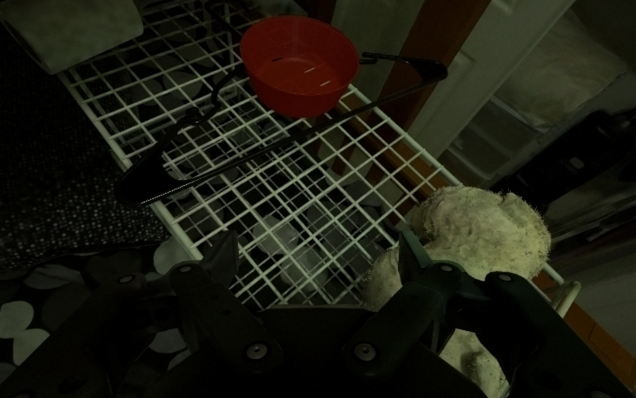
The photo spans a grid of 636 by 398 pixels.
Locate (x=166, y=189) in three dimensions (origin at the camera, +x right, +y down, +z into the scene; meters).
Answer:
(-0.130, -0.009, 0.270)

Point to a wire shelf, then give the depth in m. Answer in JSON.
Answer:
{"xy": [408, 139], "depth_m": 0.346}

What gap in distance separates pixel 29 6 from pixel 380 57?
1.162 ft

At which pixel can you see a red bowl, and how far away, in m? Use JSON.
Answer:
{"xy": [287, 88], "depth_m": 0.350}

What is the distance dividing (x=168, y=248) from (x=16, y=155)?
256mm

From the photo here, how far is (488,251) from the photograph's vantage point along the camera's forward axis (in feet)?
0.672

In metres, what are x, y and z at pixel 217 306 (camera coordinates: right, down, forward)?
(-0.029, 0.031, 0.090)

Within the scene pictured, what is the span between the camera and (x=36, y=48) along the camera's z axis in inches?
10.95

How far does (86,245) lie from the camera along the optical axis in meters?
0.501

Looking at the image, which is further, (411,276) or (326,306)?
(411,276)

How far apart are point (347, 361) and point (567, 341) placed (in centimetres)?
6.0

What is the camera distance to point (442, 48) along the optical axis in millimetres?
467

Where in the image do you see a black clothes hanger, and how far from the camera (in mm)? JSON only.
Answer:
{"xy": [153, 179], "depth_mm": 272}

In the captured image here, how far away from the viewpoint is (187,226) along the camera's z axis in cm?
60.5

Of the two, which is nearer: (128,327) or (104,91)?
(128,327)

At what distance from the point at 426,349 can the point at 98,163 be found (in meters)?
0.591

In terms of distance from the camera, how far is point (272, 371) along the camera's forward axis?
0.071 meters

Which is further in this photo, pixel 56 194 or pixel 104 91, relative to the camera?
pixel 104 91

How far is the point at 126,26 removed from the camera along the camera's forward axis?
0.325 m

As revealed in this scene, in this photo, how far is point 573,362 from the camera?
7.4 cm
